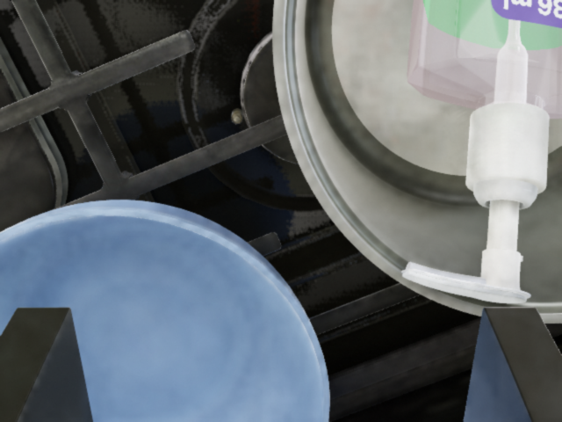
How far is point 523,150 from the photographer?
0.22 meters

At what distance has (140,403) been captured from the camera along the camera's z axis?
337 mm

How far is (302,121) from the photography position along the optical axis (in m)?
0.21

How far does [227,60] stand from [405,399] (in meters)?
0.21

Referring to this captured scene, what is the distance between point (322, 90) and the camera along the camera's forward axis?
11.54 inches

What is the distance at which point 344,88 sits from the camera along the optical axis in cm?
29.5

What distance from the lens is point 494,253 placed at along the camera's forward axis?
218 millimetres

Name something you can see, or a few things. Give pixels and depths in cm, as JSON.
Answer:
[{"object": "stove grate", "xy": [75, 90], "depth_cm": 29.5}]

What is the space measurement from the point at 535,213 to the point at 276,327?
0.13 metres

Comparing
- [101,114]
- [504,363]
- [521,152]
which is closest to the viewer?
[504,363]

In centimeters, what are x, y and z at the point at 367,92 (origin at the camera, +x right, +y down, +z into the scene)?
(3.9, -5.3, 29.6)

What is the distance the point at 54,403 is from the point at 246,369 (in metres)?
0.26

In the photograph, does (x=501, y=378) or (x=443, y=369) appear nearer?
(x=501, y=378)

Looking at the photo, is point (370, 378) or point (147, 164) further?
point (147, 164)

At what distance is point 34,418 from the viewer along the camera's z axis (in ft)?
0.24

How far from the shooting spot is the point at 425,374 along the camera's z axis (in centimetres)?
34.9

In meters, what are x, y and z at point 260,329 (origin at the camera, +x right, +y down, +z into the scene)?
(-0.010, 0.058, 0.324)

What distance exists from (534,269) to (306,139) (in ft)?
0.36
